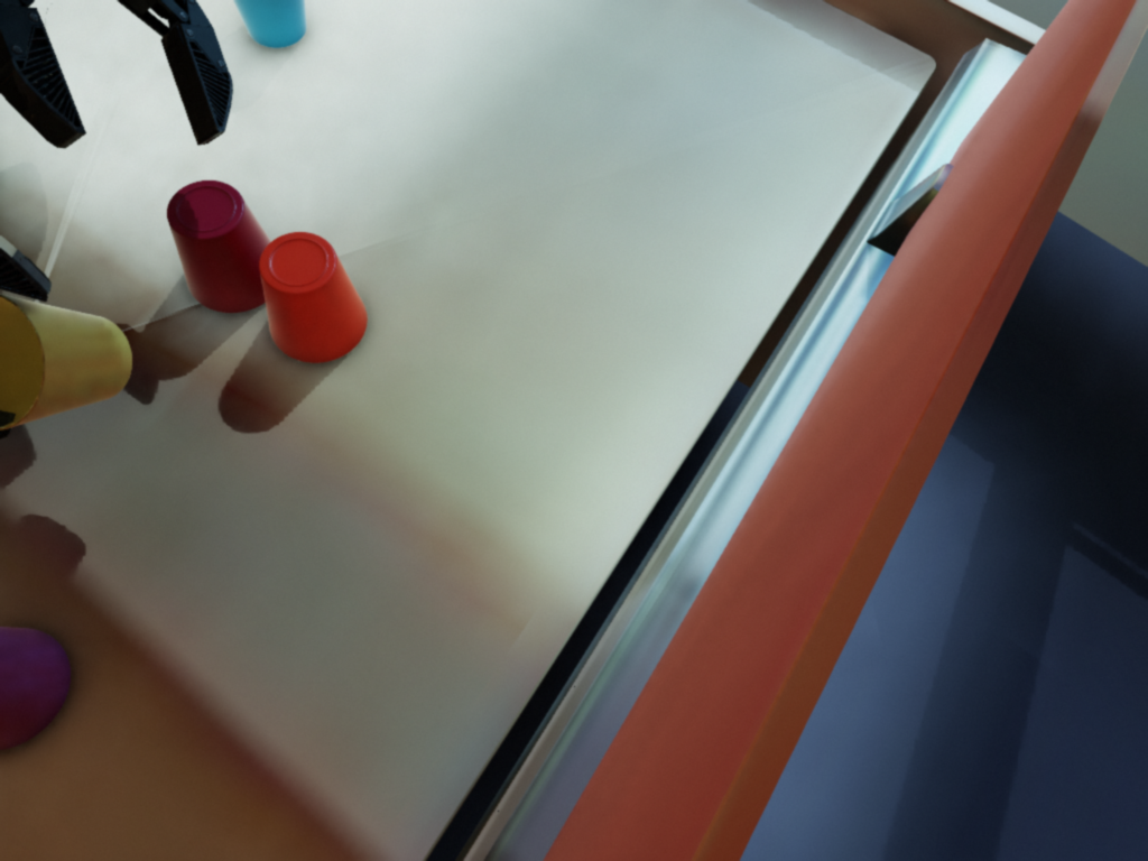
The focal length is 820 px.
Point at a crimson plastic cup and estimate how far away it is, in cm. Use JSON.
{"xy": [212, 227], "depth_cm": 58.5}
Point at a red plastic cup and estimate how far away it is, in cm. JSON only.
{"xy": [311, 269], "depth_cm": 57.9}
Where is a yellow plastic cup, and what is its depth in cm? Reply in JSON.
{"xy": [36, 340], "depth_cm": 50.4}
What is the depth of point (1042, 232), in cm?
27.2
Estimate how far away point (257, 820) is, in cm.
51.2
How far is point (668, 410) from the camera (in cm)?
65.4
